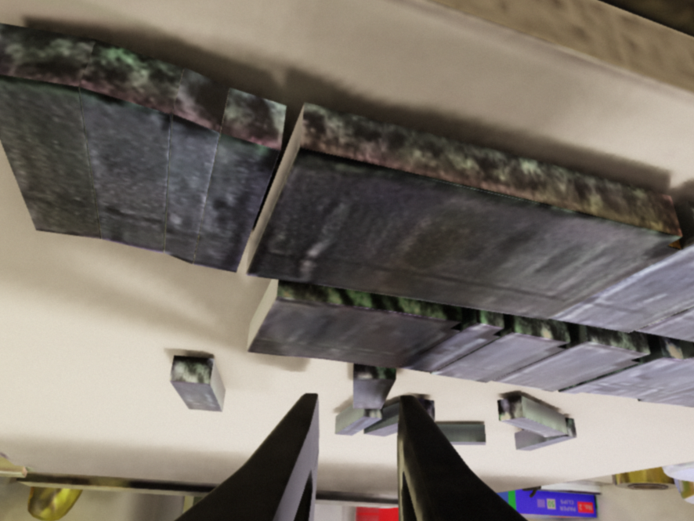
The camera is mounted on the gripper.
* **line length the metal type block @ 28,66 to the surface at 461,517:** 6.3 cm
* **line length the surface at 582,197 to the surface at 540,496:** 70.9 cm
* **line length the surface at 256,389 to the surface at 101,477:** 23.1 cm
* **line length the surface at 399,275 to the surface at 24,277:** 5.8 cm
* **the metal type block @ 28,66 z-depth:** 4.0 cm
* **distant one of the surface at 540,496, the surface at 582,197:** The surface at 540,496
